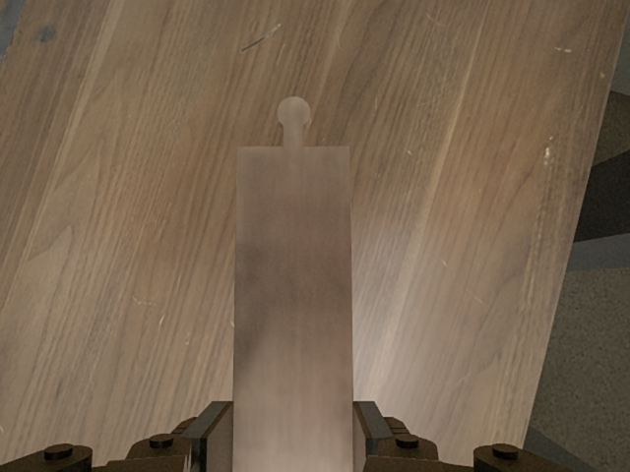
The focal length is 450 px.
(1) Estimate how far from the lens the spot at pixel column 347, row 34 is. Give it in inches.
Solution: About 14.1 inches
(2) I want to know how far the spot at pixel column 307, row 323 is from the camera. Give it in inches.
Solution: About 5.4 inches
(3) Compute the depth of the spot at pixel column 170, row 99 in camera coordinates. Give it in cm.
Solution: About 35.3 centimetres
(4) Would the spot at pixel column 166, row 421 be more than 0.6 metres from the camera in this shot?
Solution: No
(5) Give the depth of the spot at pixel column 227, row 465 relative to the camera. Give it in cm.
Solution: About 12.4 centimetres
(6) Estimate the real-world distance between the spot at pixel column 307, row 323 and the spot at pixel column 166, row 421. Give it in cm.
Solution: About 24.2 centimetres
